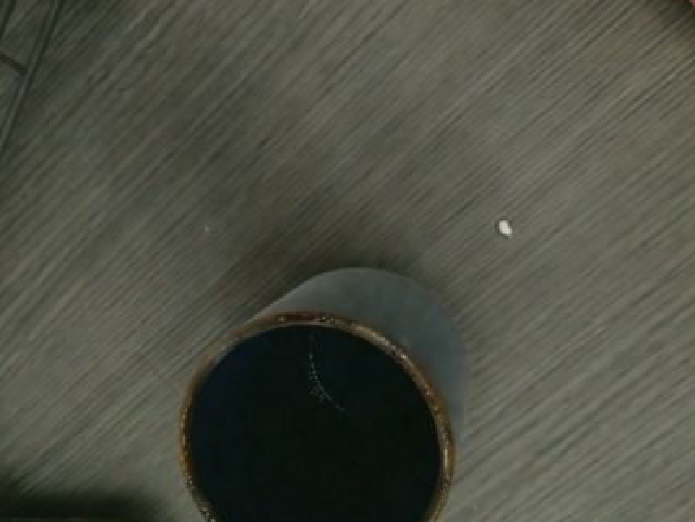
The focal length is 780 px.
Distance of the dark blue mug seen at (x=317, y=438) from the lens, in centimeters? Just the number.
24

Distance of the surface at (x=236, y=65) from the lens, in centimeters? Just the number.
25

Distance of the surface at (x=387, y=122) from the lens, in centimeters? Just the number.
24

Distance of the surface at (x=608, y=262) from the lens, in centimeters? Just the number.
23

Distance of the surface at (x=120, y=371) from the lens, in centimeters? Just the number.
27

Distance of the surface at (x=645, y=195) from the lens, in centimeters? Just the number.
23

